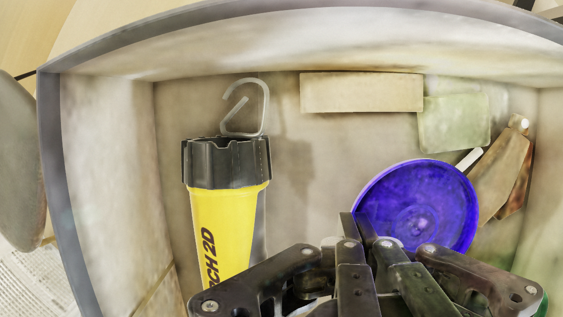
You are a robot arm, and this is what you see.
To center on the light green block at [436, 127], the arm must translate right.
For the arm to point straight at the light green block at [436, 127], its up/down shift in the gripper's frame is 56 mm up.
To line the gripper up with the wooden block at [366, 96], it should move 11 mm to the right and 74 mm up.
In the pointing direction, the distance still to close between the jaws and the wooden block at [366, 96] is 24 mm.
